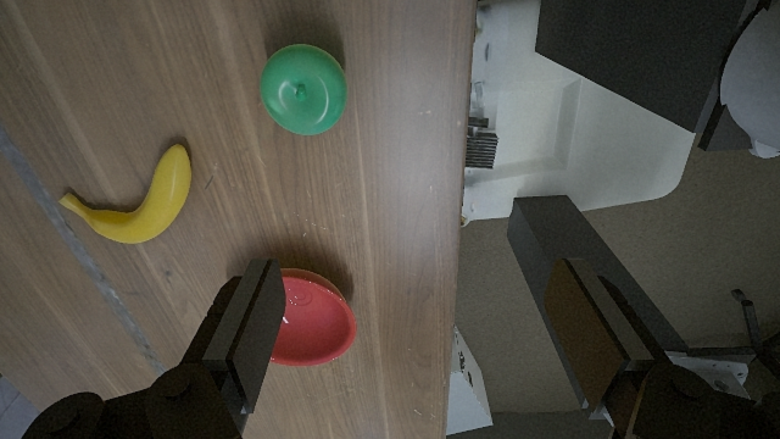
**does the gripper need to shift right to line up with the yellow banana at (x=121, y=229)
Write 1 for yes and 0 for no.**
0

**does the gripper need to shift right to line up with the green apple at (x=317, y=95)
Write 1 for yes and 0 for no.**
0

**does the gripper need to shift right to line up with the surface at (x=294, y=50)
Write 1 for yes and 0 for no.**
0

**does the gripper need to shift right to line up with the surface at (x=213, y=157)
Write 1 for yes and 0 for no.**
0

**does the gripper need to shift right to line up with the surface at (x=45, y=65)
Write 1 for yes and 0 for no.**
0

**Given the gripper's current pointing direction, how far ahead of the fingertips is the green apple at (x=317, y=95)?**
It's 19.5 cm.

